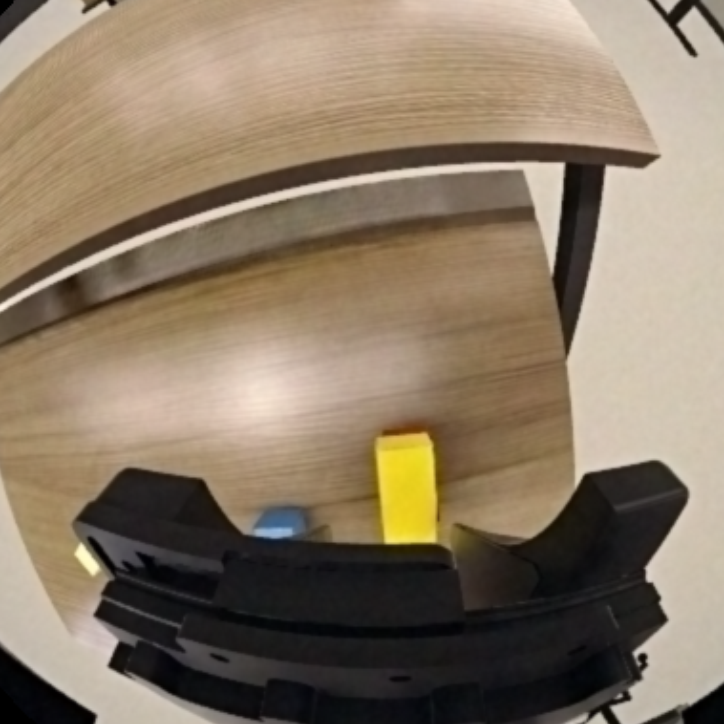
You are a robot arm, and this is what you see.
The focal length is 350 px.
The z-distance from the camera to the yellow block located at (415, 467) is 174 millimeters.
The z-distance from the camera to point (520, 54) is 93 millimeters.
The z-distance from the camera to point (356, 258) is 231 millimeters.
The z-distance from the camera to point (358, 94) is 97 millimeters.
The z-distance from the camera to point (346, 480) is 235 millimeters.
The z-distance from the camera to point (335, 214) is 230 millimeters.
